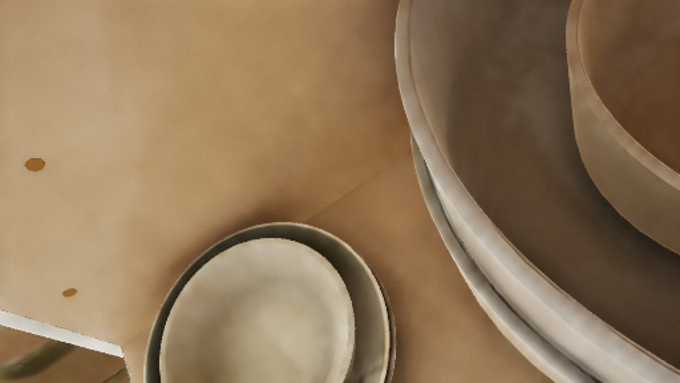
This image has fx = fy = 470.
**Question:** does pixel (x=206, y=221) exceed 7.9 cm in distance from the camera
(Y/N)
**Answer:** Y

**Question:** What distance separates pixel (x=206, y=221) from pixel (x=310, y=265), in cm? Number only.
**Answer:** 4.3

**Question:** Please give distance of pixel (x=599, y=305) from pixel (x=571, y=323). I need it in cm. Number only.
**Answer:** 6.6

